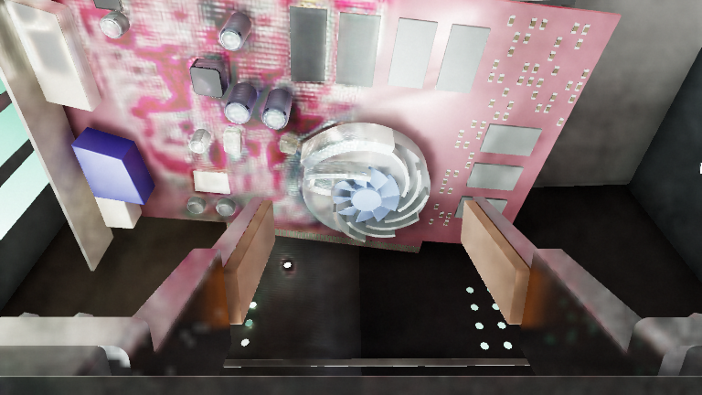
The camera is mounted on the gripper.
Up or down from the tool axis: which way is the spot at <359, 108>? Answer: You'd move up.
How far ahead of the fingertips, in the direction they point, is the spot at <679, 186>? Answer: Around 3.9 centimeters forward.
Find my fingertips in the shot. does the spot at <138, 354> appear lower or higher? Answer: The spot at <138, 354> is lower in the shot.
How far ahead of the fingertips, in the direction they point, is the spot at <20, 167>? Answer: Around 7.8 centimeters forward.
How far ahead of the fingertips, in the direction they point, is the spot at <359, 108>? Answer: Around 0.6 centimeters forward.
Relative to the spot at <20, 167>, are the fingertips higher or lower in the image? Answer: The fingertips are lower in the image.
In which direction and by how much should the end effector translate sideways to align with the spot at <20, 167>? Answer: Estimate: 17.7 centimeters left.
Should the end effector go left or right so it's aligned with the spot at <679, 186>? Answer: My answer: right.
